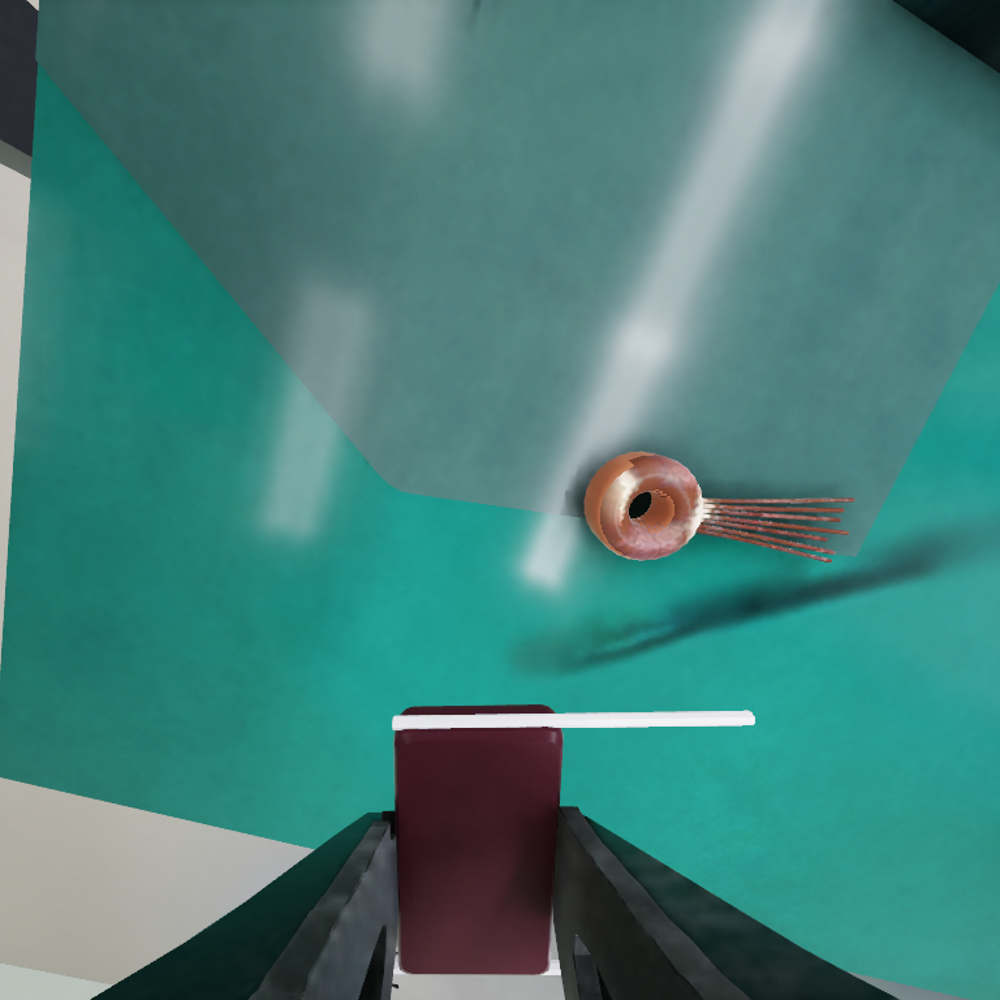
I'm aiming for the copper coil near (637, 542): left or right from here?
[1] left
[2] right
[2]
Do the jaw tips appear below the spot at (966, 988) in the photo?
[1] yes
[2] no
[2]
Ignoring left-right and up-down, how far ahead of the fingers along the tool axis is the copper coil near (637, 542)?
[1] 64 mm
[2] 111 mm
[1]
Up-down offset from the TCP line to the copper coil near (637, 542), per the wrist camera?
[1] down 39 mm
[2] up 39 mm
[2]
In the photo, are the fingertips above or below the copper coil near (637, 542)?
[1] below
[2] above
[1]
